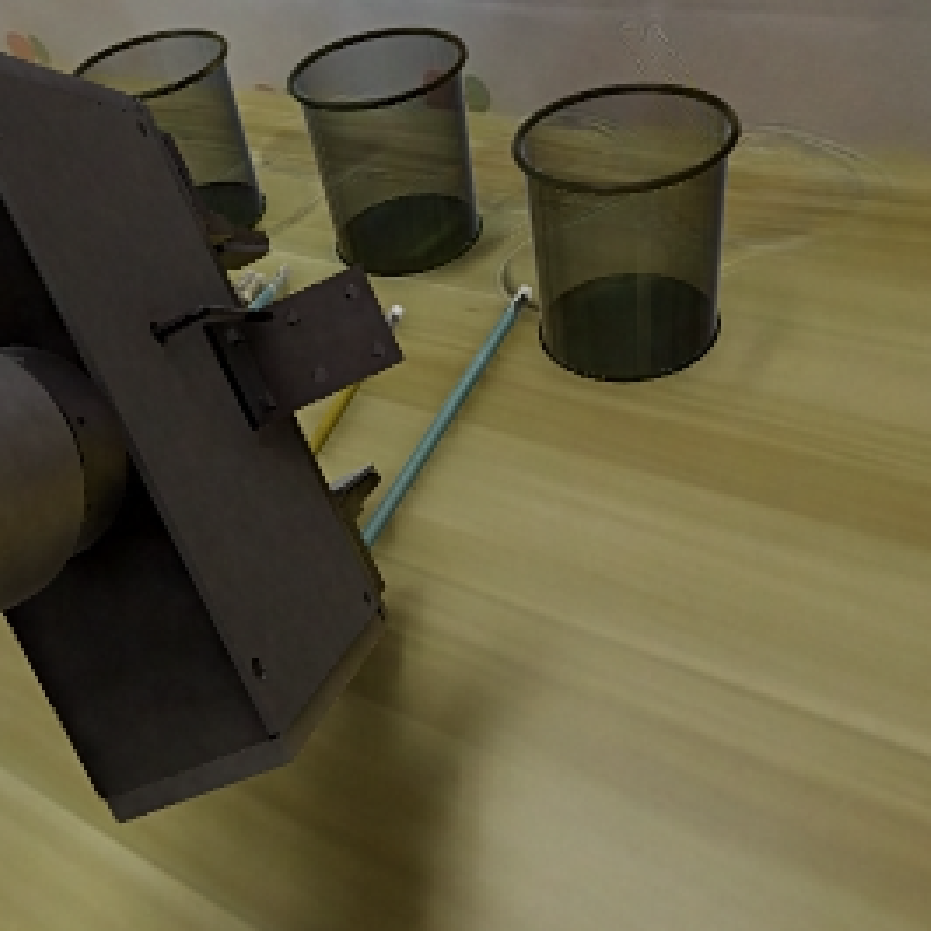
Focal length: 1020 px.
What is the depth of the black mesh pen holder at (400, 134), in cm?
54.1
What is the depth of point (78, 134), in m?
0.219
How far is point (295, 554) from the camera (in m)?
0.235
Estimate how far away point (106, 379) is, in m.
0.190
